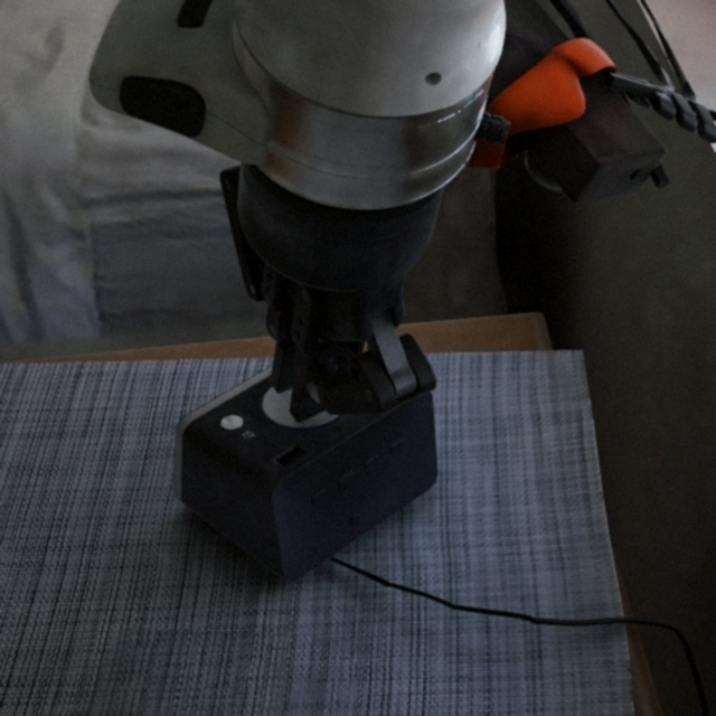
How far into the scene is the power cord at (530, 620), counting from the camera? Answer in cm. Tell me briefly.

65.5 cm.

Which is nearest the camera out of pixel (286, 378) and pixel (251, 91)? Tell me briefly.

Pixel (251, 91) is closer.

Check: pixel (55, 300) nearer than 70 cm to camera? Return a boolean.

False

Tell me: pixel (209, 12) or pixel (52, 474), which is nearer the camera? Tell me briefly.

The nearer one is pixel (209, 12).

